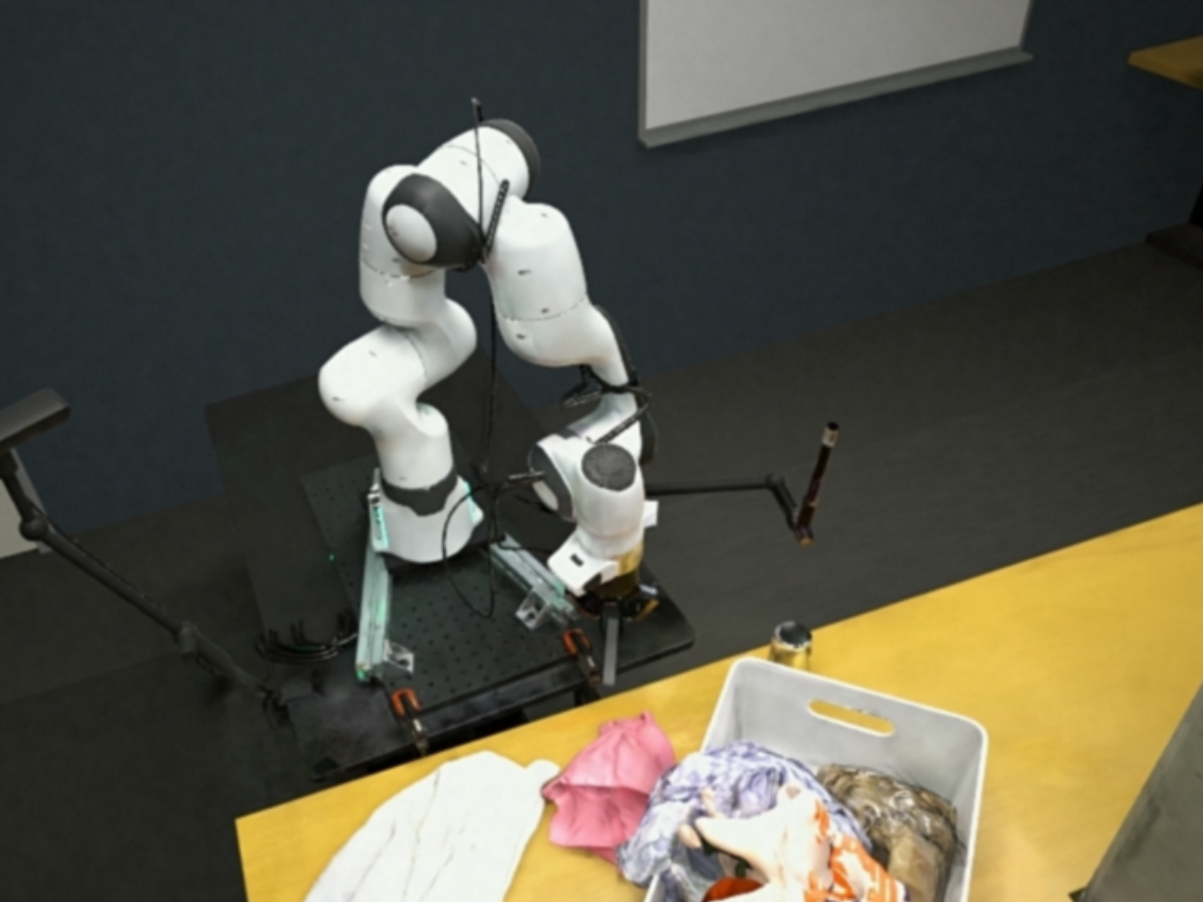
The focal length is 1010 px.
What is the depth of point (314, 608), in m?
1.631
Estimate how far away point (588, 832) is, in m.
1.260
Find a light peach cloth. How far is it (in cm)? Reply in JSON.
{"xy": [836, 896], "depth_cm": 102.5}
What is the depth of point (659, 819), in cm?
109.3
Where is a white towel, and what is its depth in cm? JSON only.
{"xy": [408, 887], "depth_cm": 122.3}
